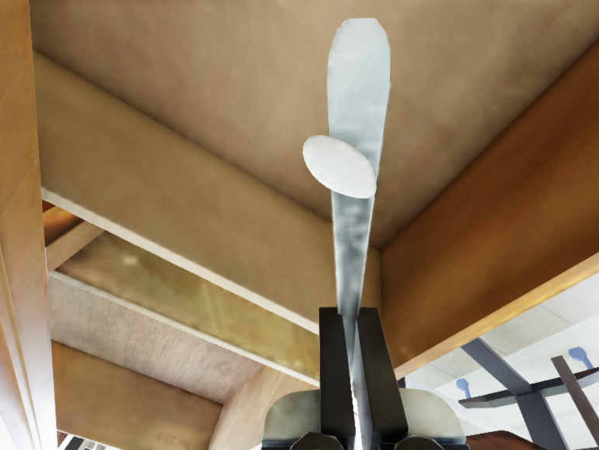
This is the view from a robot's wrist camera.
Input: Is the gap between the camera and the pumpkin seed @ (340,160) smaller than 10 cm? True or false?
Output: true
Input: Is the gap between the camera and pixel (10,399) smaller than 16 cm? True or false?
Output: false
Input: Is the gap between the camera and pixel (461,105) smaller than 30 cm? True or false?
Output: true
